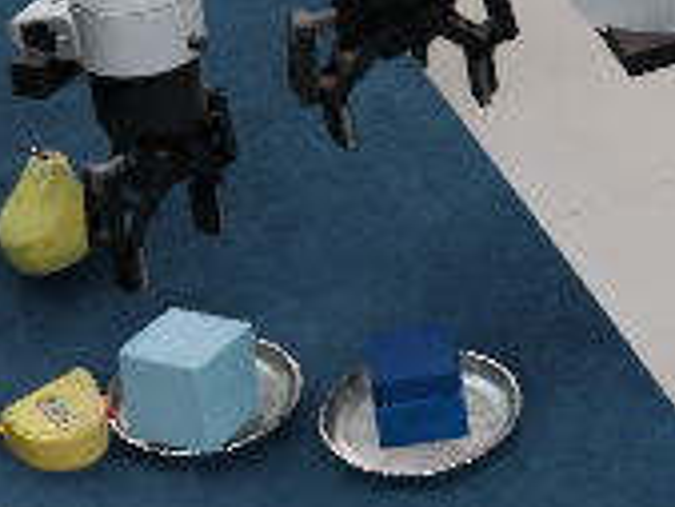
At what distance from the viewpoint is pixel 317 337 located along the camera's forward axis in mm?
3686

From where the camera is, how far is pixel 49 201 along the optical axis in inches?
147.94

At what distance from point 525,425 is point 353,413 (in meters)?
0.122

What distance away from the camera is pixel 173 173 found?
3512 mm

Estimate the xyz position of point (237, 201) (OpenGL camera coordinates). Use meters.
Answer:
(-0.073, 0.038, -3.835)

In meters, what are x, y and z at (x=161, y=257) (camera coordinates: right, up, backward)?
(-0.128, -0.003, -3.791)

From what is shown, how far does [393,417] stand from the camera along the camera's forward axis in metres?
3.549

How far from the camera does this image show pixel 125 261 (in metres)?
3.494

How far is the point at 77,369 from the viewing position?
3.638 m

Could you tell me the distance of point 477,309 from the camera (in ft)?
12.096

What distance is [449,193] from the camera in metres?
3.807
